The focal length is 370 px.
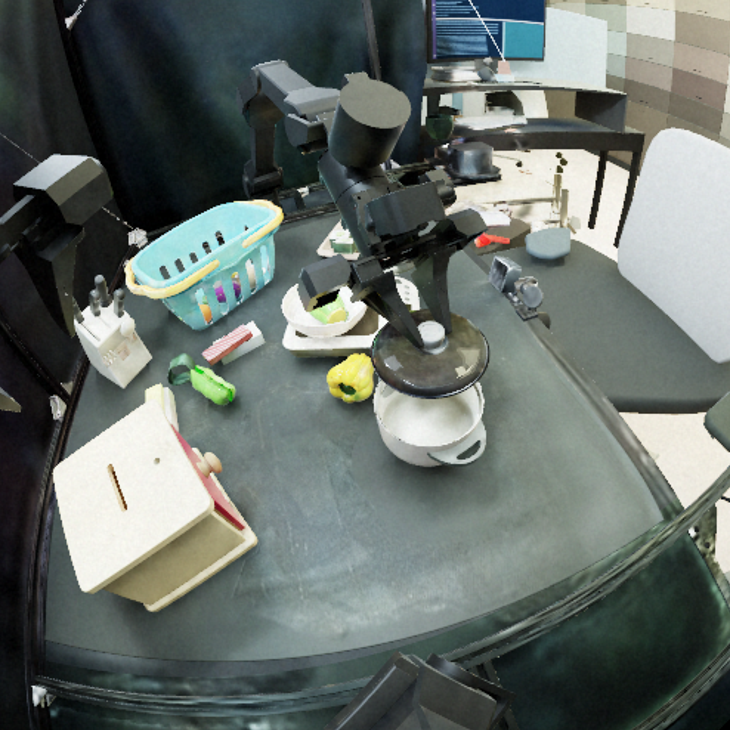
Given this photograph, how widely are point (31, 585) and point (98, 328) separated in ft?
1.22

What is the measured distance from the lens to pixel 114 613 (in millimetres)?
278

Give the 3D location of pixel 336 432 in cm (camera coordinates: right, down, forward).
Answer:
(-3.3, 7.8, 42.3)

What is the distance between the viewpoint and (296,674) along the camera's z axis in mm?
249

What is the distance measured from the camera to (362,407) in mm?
443

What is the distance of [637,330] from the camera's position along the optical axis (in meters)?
0.74

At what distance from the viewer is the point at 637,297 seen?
818mm

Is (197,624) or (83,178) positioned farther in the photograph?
(197,624)

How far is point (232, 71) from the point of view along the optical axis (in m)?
0.71

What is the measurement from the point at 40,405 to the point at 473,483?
23.99 inches

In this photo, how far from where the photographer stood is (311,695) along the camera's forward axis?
22.2 centimetres

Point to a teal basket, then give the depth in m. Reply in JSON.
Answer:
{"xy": [222, 219], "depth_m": 0.634}

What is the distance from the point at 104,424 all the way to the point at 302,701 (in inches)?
17.92

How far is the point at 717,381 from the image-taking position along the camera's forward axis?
1.968ft

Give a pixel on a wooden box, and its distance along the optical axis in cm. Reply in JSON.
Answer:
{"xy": [145, 546], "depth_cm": 23.5}

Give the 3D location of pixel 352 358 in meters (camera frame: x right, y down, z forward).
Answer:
(-0.015, -0.008, 0.450)

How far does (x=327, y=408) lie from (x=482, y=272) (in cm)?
35.3

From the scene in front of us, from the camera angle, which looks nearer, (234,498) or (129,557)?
(129,557)
